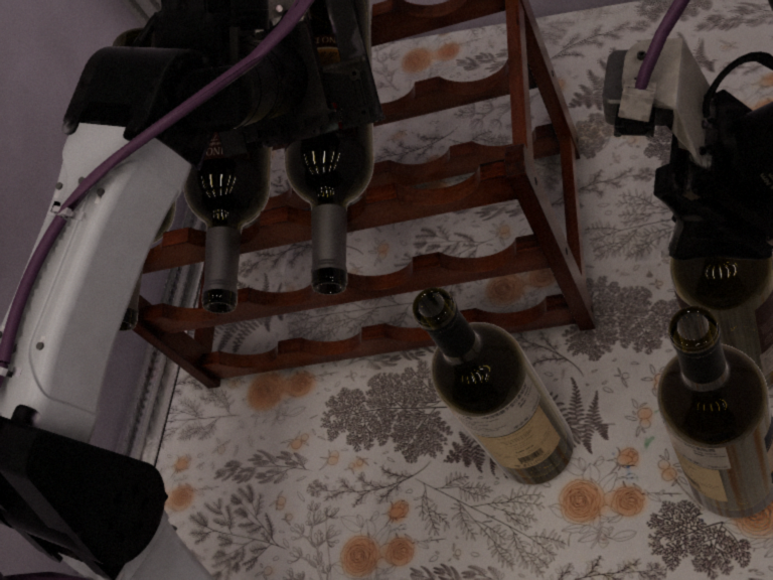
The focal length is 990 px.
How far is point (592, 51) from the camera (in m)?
1.124
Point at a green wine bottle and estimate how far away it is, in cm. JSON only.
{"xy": [470, 359], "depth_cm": 73.3}
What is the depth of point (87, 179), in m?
0.559
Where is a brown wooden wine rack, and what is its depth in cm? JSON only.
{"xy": [533, 67], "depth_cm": 93.8}
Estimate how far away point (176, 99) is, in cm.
58.3
